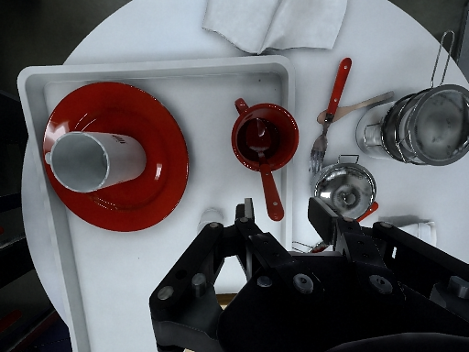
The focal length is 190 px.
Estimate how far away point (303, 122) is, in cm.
32.9
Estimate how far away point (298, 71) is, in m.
0.316
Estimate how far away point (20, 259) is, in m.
0.458
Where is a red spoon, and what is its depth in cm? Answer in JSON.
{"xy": [258, 143], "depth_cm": 31.1}
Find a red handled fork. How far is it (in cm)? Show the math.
Location: (338, 88)
Endpoints: (312, 172), (345, 57)
Size in the image = √((345 - 312)² + (172 - 57)²) = 120 px
True size ≈ 18.7 cm
Depth = focal length · true size / size in the image = 190 · 18.7 / 120 = 29.6 cm
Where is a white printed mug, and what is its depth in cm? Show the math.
Location: (110, 155)
Endpoints: (95, 132), (95, 190)
Size in the image = 190 - 132 = 58 px
True size ≈ 7.8 cm
Depth = focal length · true size / size in the image = 190 · 7.8 / 58 = 25.6 cm
